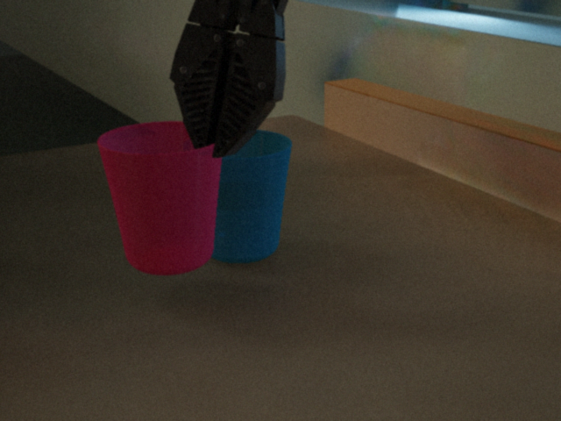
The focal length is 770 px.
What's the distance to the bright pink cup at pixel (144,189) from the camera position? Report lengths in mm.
around 456 mm
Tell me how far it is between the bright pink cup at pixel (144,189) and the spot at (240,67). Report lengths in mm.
around 91 mm
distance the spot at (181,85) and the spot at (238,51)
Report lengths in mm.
around 40 mm
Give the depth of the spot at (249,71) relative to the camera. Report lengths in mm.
around 450 mm
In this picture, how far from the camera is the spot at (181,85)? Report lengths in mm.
around 460 mm
